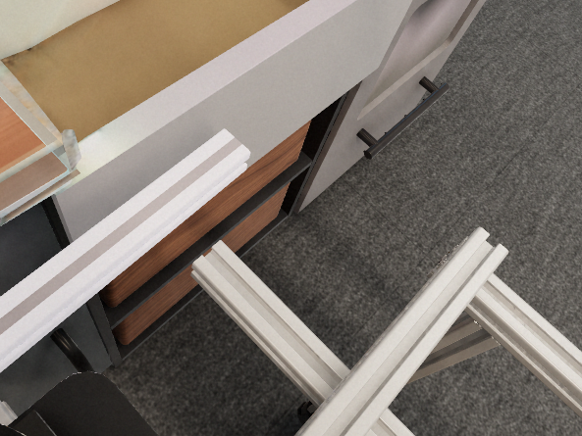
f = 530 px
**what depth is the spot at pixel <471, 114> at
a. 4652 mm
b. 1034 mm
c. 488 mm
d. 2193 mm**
b

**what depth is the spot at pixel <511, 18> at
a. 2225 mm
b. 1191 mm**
b

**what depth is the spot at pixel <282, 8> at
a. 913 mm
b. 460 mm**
b

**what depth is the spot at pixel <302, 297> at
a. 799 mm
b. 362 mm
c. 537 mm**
a

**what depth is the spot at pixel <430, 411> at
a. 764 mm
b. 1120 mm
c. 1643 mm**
a

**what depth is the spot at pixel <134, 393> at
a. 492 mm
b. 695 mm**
b

